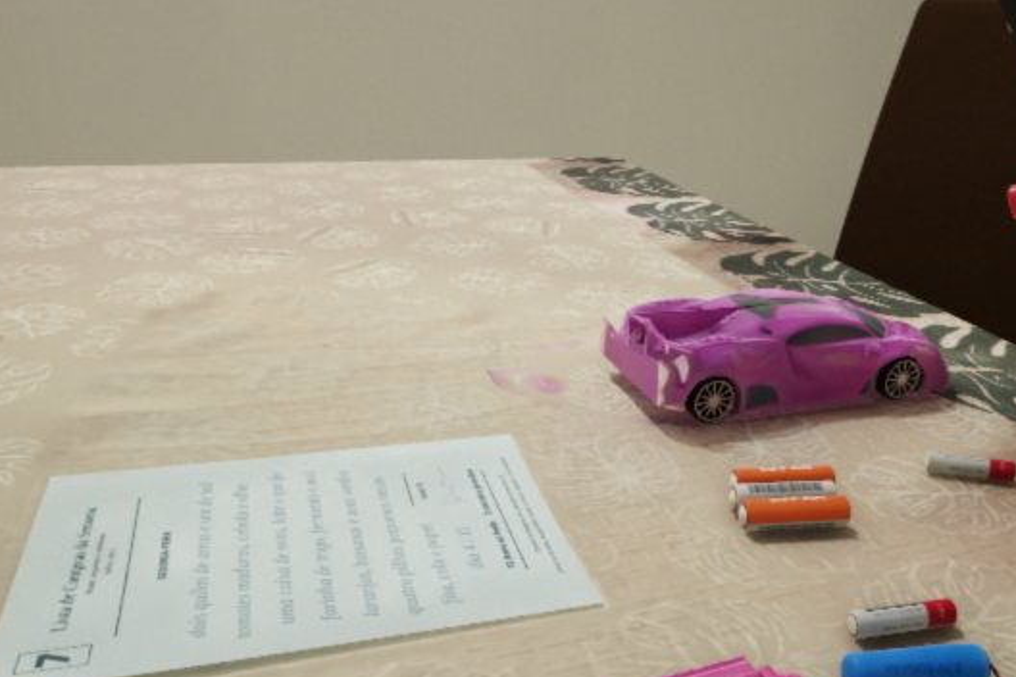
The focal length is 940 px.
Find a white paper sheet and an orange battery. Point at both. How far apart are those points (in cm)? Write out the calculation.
White paper sheet: pixel (299, 535), depth ≈ 40.2 cm
Orange battery: pixel (749, 512), depth ≈ 41.8 cm
Gap in the image plane ≈ 19.5 cm
Depth gap = 41.8 − 40.2 = 1.6 cm
Straight-line distance = √(gap in the image plane² + depth gap²) = √(19.5² + 1.6²) = 19.6 cm
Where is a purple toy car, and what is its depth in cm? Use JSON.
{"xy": [818, 345], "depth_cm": 54.4}
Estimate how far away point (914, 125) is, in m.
1.133
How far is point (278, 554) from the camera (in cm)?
38.8
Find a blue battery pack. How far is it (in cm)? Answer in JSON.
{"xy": [941, 664], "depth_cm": 32.8}
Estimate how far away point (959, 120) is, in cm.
107.9
